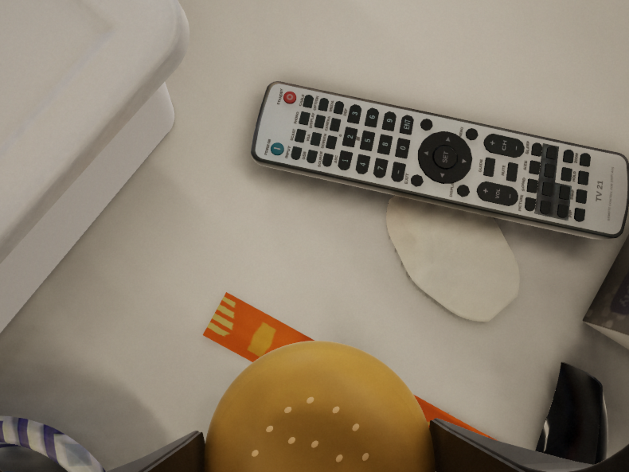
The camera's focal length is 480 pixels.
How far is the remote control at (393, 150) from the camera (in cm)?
26.0
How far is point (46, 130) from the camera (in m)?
0.164
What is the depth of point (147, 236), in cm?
28.4
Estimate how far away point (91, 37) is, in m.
0.169
